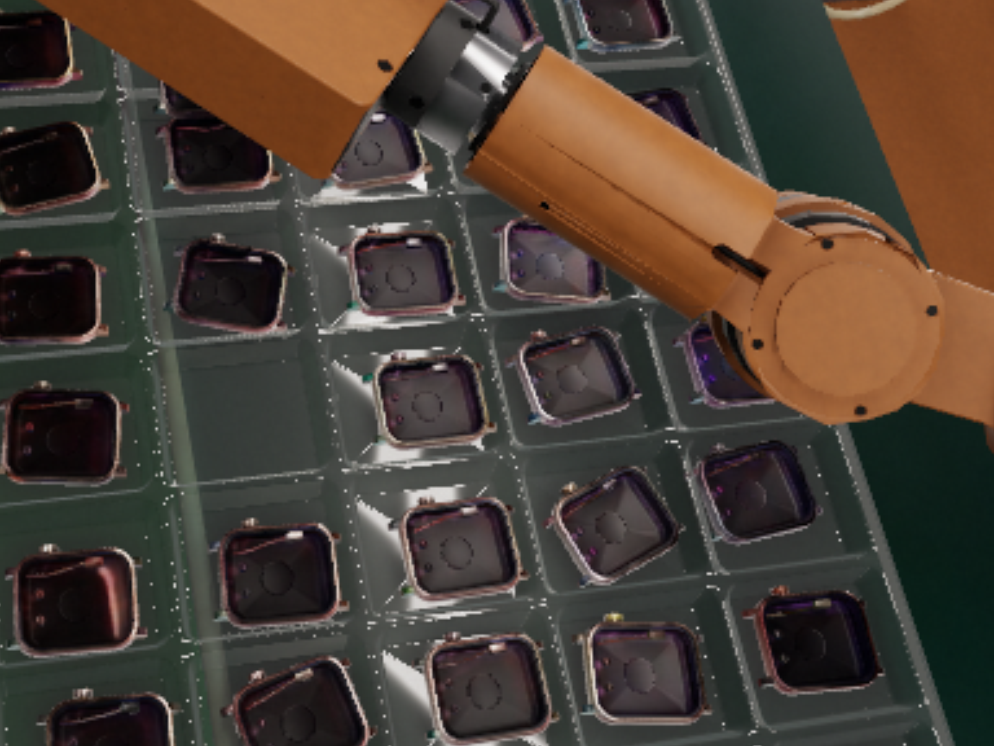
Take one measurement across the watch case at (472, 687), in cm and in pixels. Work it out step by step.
True size ~ 4.6 cm
Edges: (427, 696), (545, 674)
Size in pixels = sqrt((545 - 427)**2 + (696 - 674)**2) = 120 px
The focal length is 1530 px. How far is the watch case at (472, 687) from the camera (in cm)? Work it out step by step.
Distance from the camera = focal length * true size / size in pixels = 1530 * 4.6 / 120 = 58.6 cm
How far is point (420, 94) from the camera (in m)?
0.485
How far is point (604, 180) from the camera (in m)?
0.475
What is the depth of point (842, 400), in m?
0.487
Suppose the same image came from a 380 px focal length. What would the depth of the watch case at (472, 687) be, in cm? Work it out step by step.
Distance from the camera = focal length * true size / size in pixels = 380 * 4.6 / 120 = 14.6 cm
